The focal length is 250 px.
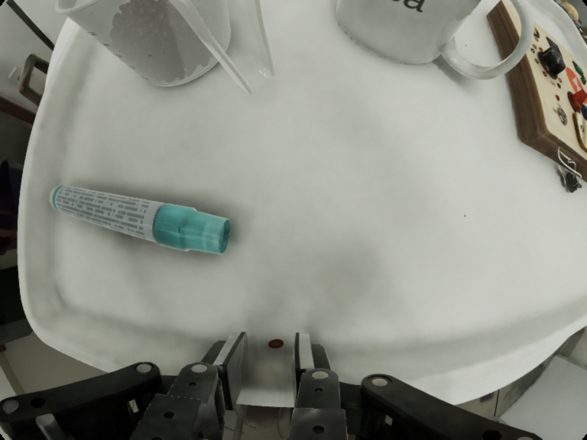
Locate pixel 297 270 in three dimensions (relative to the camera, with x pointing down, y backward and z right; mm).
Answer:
(26, -124, 2)

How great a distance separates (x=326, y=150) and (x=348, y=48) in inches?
2.98

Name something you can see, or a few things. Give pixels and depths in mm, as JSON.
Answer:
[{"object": "white mug", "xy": [417, 35], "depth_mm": 102}]

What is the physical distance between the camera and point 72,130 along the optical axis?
5.07 inches

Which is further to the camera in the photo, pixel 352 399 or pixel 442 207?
pixel 442 207

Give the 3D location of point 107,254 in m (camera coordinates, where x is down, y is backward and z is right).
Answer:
(0.021, -0.124, -0.115)

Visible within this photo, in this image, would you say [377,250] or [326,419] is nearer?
[326,419]

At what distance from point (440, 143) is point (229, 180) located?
0.125m

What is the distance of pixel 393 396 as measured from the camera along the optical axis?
5.2 centimetres

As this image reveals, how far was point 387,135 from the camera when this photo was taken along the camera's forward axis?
5.04 inches

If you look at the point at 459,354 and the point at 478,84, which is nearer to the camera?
the point at 459,354

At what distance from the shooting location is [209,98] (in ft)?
0.424

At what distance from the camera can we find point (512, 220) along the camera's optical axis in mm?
125

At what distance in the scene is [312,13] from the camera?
5.25 inches

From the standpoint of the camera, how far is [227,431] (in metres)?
0.809

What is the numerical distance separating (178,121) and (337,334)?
149mm

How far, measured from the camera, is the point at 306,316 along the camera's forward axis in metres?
0.122

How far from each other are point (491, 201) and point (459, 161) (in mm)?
35
